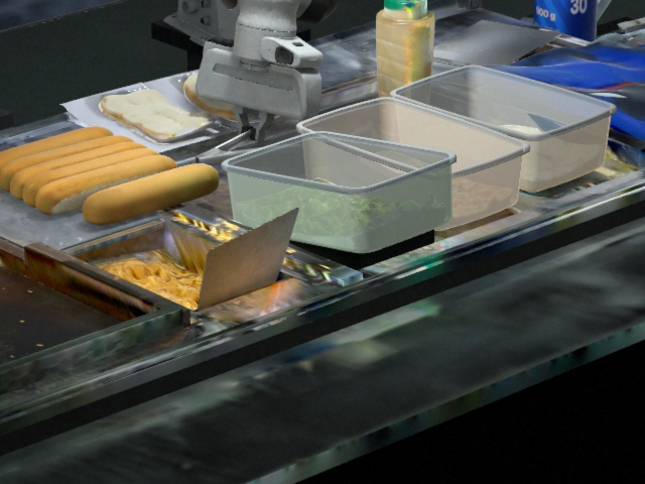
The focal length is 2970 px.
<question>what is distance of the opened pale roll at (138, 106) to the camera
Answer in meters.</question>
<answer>4.46</answer>
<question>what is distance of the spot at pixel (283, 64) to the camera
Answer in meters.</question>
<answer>4.28</answer>
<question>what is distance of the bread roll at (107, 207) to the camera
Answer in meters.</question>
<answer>4.05</answer>
